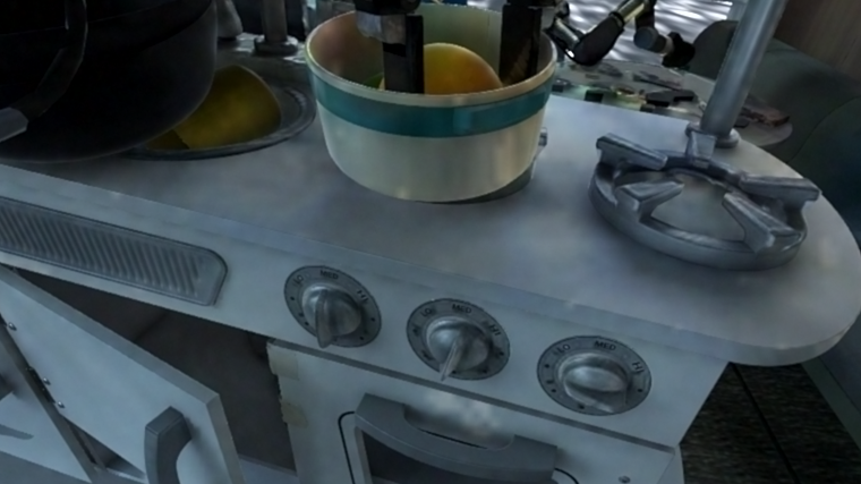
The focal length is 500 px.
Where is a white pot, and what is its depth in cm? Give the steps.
Position in the image: (445, 132)
Endpoints: (316, 98), (542, 122)
Size in pixels = √((542 − 316)² + (122 − 98)²) = 227 px
Real size ≈ 10.7 cm
Distance from the camera = focal length × real size ÷ size in pixels = 500 × 10.7 ÷ 227 = 23.6 cm
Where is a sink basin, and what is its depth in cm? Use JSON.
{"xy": [300, 111], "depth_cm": 37.9}
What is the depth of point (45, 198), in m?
0.295
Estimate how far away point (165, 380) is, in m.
0.291
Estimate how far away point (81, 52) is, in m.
0.144
